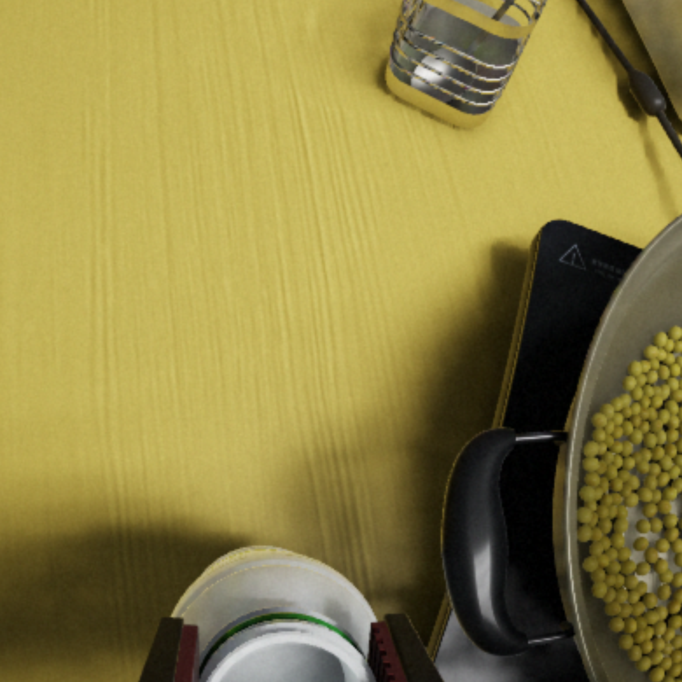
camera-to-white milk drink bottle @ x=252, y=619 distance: 13.2 centimetres
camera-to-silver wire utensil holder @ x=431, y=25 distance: 42.7 centimetres
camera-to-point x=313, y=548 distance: 32.9 centimetres
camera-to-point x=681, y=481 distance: 30.0 centimetres
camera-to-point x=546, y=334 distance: 32.1 centimetres
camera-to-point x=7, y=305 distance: 34.4 centimetres
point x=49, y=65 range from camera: 39.1 centimetres
